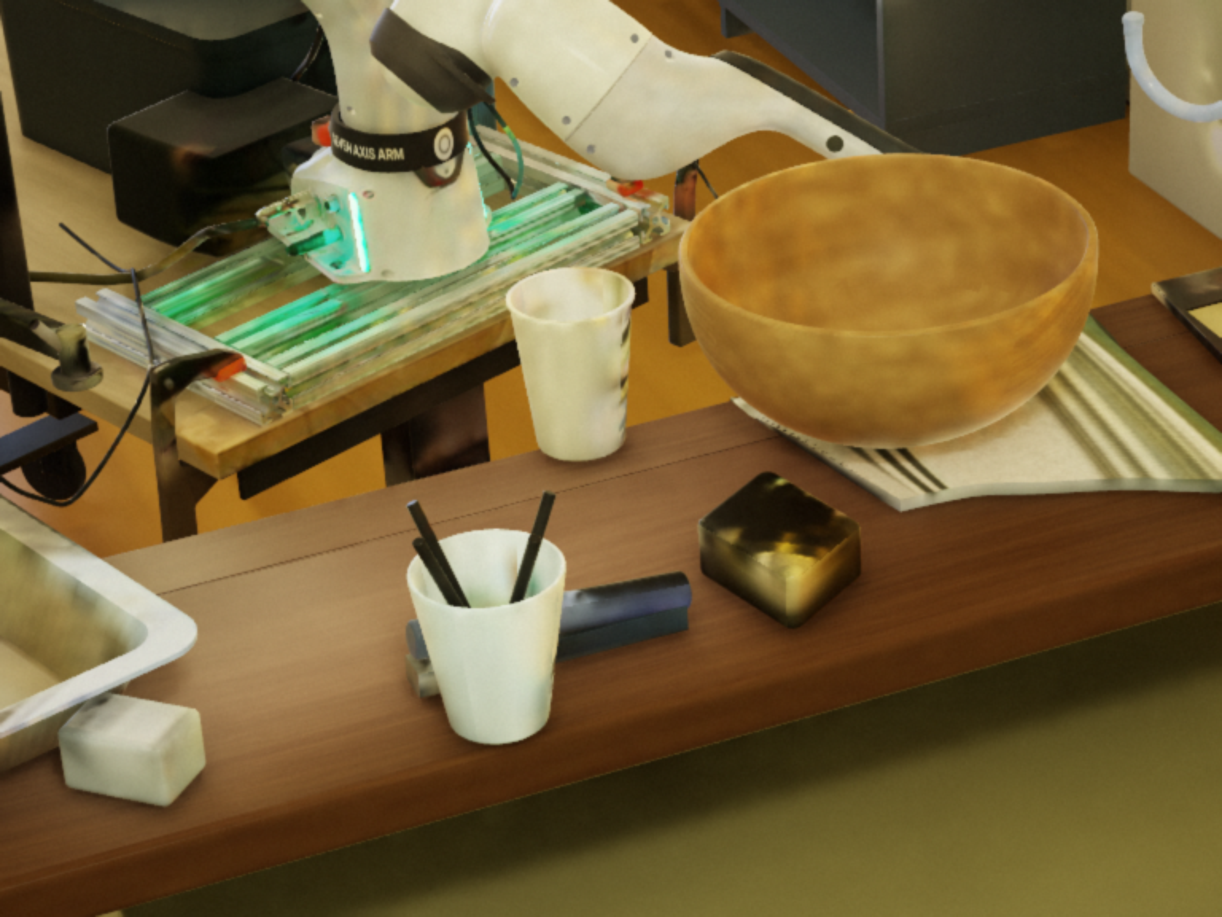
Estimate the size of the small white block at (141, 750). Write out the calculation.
True size: about 8.9 cm
Edges: (57, 733), (205, 763)
Size in the image = sqrt((205 - 57)^2 + (763 - 733)^2) = 151 px
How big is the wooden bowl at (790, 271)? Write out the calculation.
True size: about 26.7 cm
Edges: (684, 300), (1093, 300)
Size in the image = 1093 - 684 = 409 px
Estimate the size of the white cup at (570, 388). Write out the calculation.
True size: about 13.2 cm
Edges: (570, 267), (570, 461)
Size in the image = 461 - 267 = 194 px
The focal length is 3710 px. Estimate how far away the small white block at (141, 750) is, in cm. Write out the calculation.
Depth = focal length * true size / size in the image = 3710 * 8.9 / 151 = 218.7 cm
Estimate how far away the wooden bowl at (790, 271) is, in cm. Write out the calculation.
Depth = focal length * true size / size in the image = 3710 * 26.7 / 409 = 242.2 cm
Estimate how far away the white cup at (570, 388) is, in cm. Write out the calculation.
Depth = focal length * true size / size in the image = 3710 * 13.2 / 194 = 252.4 cm
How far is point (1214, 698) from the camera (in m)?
2.495
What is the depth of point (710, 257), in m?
2.541
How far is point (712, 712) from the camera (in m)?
2.261
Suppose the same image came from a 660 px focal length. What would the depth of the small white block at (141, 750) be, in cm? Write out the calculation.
Depth = focal length * true size / size in the image = 660 * 8.9 / 151 = 38.9 cm
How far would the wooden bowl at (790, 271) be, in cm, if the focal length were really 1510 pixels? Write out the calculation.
Depth = focal length * true size / size in the image = 1510 * 26.7 / 409 = 98.6 cm
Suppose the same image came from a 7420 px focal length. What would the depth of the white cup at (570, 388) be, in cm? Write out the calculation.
Depth = focal length * true size / size in the image = 7420 * 13.2 / 194 = 504.9 cm
